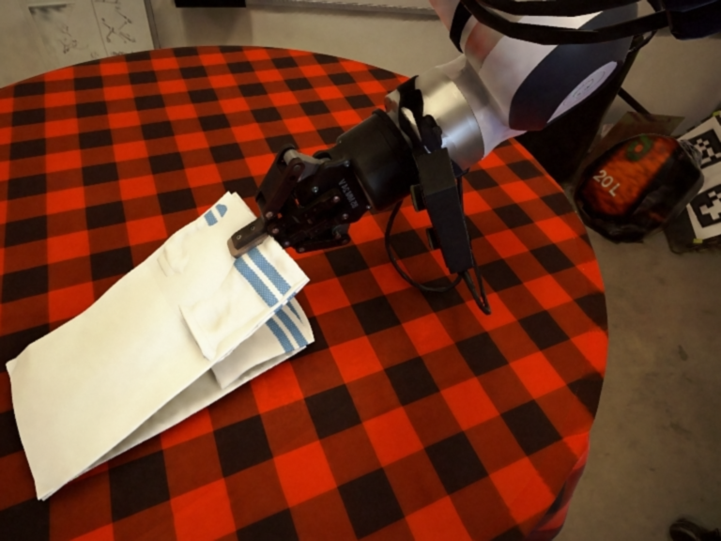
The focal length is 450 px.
(1) Looking at this photo, what's the depth of the spot at pixel (577, 321) (centimetres)? Round it. Digits only.
Solution: 49
(2) Looking at this photo, what's the depth of the white towel at (217, 311) (centimetres)? Round it. Digits only.
Solution: 38
(3) Which object has the greater depth, the spot at pixel (682, 316) or the spot at pixel (314, 216)?
Solution: spot at pixel (682, 316)
